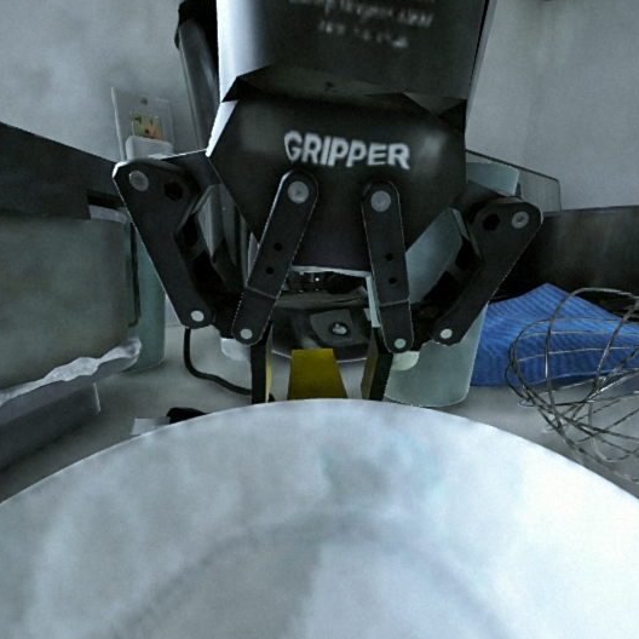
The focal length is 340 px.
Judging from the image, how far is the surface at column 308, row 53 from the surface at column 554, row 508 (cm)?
12

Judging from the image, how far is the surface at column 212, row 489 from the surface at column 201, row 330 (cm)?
35

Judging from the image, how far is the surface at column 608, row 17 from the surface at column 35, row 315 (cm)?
139

